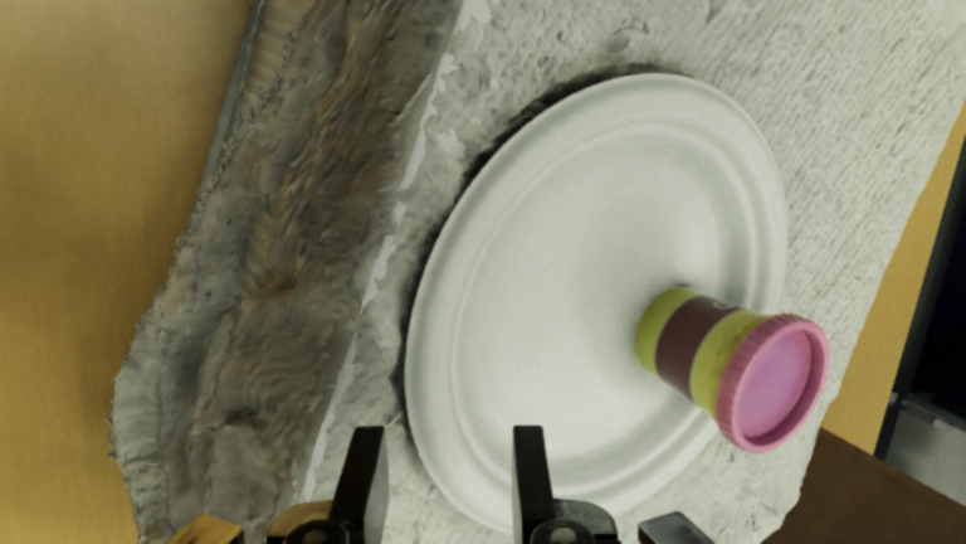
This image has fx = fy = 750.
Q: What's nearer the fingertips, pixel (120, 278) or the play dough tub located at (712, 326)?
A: The play dough tub located at (712, 326).
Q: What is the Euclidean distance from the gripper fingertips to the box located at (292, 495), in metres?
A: 0.075 metres.
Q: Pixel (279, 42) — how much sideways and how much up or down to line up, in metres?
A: 0.075 metres to the left, then 0.093 metres up.
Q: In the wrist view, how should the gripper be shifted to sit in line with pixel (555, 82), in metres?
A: 0.031 metres to the right, then 0.083 metres up.
